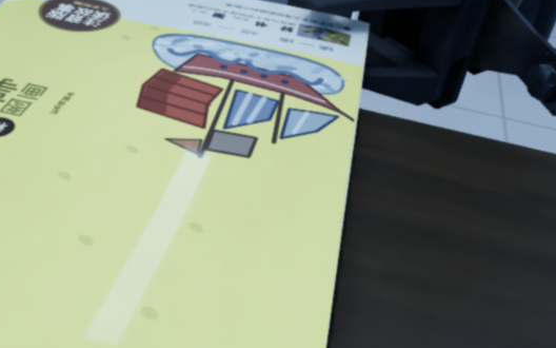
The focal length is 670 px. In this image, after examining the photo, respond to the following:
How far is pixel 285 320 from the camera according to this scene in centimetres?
18.3

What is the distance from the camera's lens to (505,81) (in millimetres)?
1925

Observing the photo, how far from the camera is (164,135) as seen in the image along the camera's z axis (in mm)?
242

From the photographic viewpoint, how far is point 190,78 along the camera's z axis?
275 mm

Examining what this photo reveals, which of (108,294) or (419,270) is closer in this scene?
(108,294)

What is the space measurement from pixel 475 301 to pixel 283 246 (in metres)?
0.064

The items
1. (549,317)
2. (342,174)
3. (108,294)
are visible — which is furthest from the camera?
(342,174)

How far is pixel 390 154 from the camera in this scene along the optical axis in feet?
0.886

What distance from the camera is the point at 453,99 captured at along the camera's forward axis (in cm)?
39.1

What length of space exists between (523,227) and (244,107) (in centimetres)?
11.5

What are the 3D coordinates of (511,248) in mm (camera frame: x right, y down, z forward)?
(82, 26, 235)

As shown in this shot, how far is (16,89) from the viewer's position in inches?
9.93

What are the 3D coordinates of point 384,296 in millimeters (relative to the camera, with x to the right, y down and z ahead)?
(33, 38, 209)

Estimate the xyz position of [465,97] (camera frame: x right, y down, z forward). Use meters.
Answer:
(0.513, -0.209, 1.821)

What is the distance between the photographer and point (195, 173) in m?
0.227

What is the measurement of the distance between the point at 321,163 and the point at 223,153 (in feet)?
0.116

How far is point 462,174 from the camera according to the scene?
0.873 ft

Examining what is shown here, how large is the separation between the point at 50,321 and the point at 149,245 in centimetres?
3.7

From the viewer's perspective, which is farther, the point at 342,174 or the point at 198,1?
the point at 198,1

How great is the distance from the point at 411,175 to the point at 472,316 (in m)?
0.069

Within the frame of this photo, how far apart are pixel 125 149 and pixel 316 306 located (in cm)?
9.0

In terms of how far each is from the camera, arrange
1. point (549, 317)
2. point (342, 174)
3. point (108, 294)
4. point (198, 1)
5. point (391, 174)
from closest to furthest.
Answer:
point (108, 294) < point (549, 317) < point (342, 174) < point (391, 174) < point (198, 1)

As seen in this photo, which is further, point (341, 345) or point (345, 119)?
point (345, 119)
